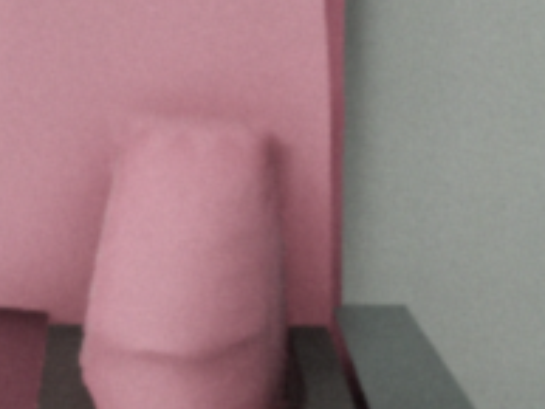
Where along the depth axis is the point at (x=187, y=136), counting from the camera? 7.8 cm
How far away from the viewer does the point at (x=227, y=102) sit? 7.9 cm
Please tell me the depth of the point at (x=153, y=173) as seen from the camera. 7.6 cm
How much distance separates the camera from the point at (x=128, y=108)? 8.0 cm
